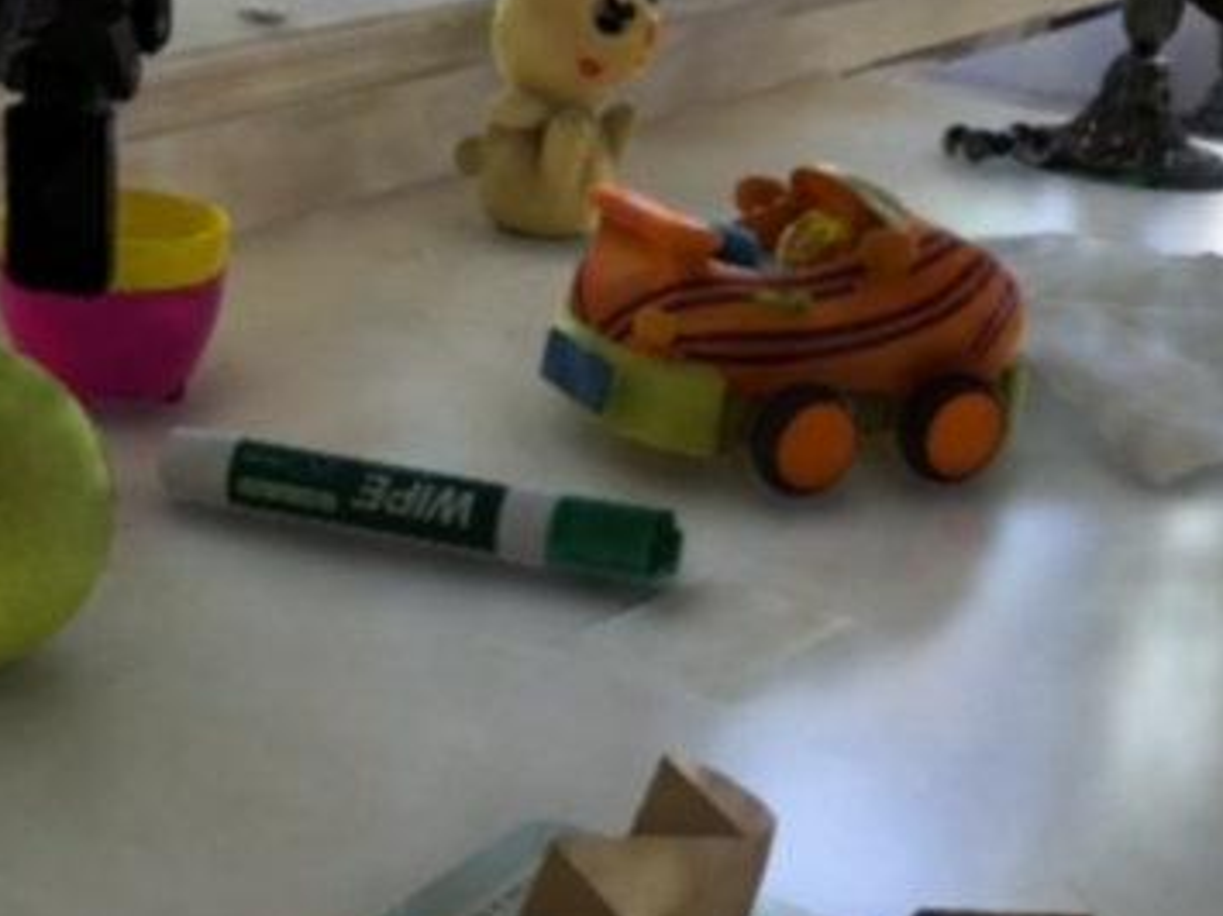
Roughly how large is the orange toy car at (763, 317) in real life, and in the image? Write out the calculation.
Real size ≈ 11.7 cm
Opposite edges: (579, 263), (1022, 393)
Size in the image = sqrt((1022 - 579)^2 + (393 - 263)^2) = 462 px
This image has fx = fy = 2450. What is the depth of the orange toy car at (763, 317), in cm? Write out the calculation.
Depth = focal length * real size / size in the image = 2450 * 11.7 / 462 = 62.0 cm
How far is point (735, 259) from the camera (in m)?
0.60
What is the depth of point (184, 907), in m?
0.40
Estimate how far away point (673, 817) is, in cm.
36.2
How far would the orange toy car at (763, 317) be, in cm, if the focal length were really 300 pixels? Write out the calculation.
Depth = focal length * real size / size in the image = 300 * 11.7 / 462 = 7.6 cm
